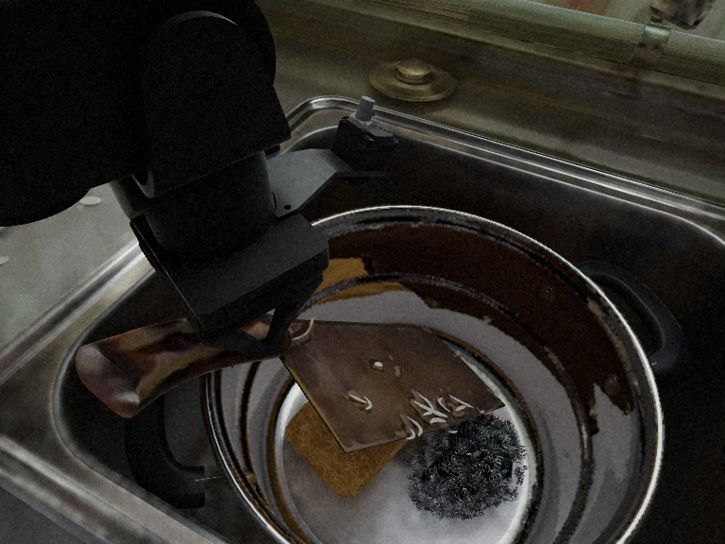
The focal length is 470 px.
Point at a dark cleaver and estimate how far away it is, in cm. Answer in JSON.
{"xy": [362, 370], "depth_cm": 35.0}
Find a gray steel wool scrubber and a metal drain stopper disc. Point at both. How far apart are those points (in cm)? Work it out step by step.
Gray steel wool scrubber: at (488, 455), depth ≈ 38.2 cm
Metal drain stopper disc: at (406, 77), depth ≈ 45.4 cm
Difference across the image ≈ 34.1 cm
Depth difference = 45.4 − 38.2 = 7.2 cm
Straight-line distance = √(difference across the image² + depth difference²) = √(34.1² + 7.2²) = 34.9 cm
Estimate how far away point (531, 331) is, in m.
0.42
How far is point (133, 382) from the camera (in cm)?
21.8
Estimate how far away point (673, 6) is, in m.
0.20
